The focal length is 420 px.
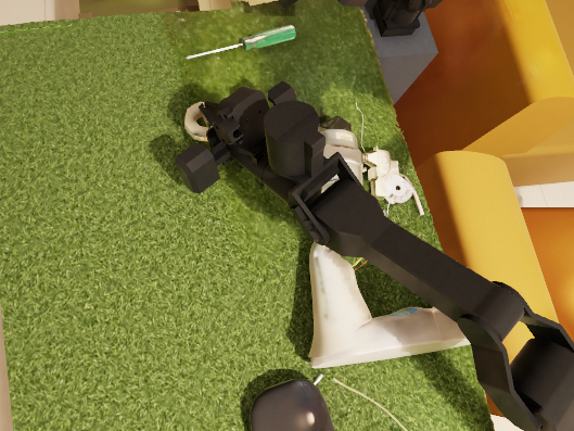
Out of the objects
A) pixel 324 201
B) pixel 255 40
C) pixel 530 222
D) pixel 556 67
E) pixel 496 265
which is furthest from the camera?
pixel 530 222

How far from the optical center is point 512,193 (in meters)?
0.810

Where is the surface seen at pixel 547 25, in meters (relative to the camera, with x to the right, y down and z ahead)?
(0.560, -0.409, 0.928)

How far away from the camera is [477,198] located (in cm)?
75.8

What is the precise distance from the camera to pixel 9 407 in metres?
1.082

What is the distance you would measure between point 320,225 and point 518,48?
2.388 feet

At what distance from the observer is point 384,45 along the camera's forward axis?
749mm

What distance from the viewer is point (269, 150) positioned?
1.460 feet

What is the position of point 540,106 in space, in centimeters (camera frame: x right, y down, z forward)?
(53.1, -22.8, 90.4)

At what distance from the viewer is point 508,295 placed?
373 mm

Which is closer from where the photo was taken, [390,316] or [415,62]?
[390,316]

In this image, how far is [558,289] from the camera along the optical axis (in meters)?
1.092

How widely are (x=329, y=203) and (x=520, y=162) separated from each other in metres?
1.020

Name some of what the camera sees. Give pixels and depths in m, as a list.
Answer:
- white mechanical component (386, 168): 0.640 m
- green screwdriver (257, 40): 0.672 m

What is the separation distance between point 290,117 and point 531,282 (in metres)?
0.565

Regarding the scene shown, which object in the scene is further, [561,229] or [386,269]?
[561,229]

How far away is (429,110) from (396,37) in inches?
19.14

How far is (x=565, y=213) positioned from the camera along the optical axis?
1162 mm
